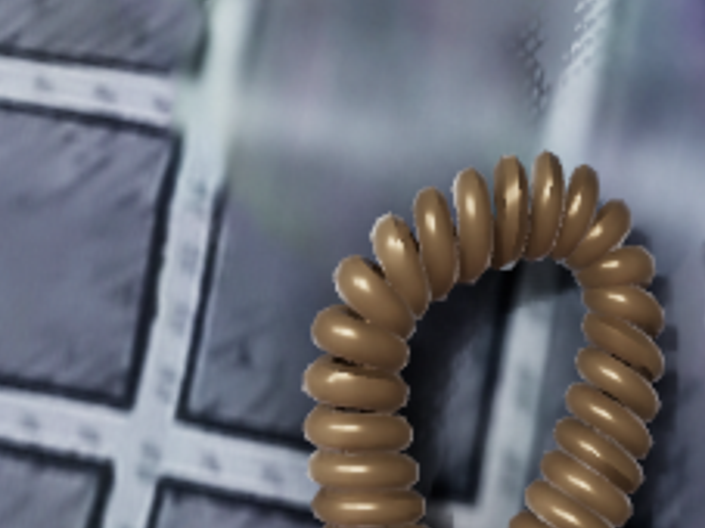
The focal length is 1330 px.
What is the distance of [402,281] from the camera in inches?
5.39

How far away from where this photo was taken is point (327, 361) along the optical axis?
0.141 metres

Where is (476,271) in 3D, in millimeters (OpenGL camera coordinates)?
(13, -1, -140)

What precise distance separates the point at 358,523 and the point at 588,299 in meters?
0.035

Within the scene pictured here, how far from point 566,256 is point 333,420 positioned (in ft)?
0.100

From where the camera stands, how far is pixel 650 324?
0.143 metres

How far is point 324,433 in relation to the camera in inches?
5.49

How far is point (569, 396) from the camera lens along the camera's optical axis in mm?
144

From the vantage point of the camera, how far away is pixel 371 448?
0.456 feet

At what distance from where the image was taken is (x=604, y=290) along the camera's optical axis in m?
0.143

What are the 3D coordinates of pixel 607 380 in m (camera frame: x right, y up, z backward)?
(0.027, -0.012, -0.141)

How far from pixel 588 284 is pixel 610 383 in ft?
0.037

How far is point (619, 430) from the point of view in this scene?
0.458 ft

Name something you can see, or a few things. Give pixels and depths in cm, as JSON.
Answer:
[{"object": "brown spiral hair tie", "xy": [573, 234], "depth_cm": 14.1}]
